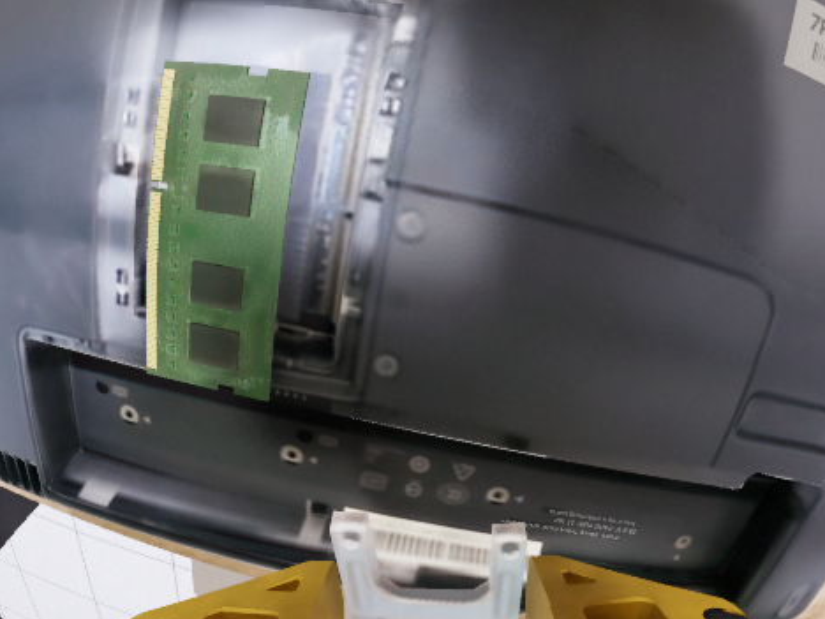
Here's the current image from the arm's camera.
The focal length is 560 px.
Along the approach direction, how far must the gripper still advance to reach the green ram module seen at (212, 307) in mm? Answer: 34 mm.
am I lined up on the green ram module to within 40 mm
Yes or no? Answer: No.
